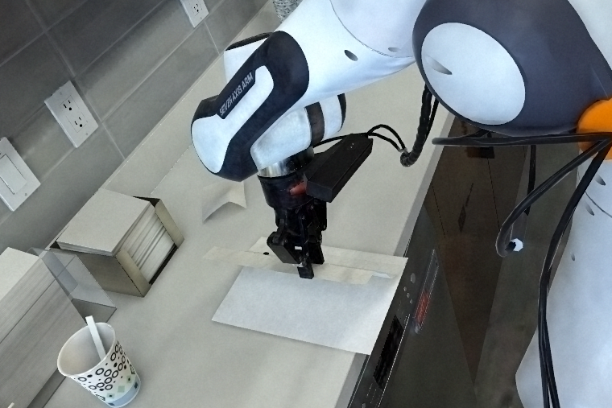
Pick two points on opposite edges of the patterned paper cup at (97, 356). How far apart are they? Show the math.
Real size ~ 13.0 cm
Edge pixels: (69, 338), (140, 385)
Apparent size = sqrt((140 - 69)**2 + (385 - 338)**2) = 85 px
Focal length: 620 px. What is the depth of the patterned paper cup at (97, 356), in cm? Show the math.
Distance = focal length * real size / apparent size = 620 * 13.0 / 85 = 94.8 cm
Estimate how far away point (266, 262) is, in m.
0.95
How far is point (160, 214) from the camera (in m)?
1.14
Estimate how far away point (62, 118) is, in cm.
114.8
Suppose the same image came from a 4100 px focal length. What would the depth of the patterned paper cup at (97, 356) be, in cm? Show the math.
Distance = focal length * real size / apparent size = 4100 * 13.0 / 85 = 627.1 cm
